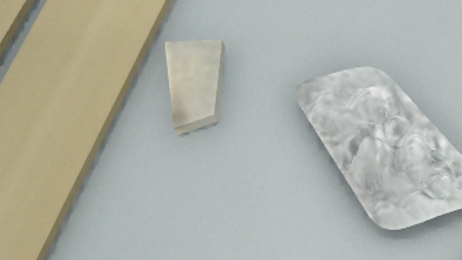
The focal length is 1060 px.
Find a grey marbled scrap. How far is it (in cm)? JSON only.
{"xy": [348, 120], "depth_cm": 14.5}
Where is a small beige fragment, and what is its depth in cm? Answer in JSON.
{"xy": [186, 81], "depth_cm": 15.5}
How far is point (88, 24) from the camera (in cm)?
16.2
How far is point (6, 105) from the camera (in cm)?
15.7
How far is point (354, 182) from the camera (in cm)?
14.2
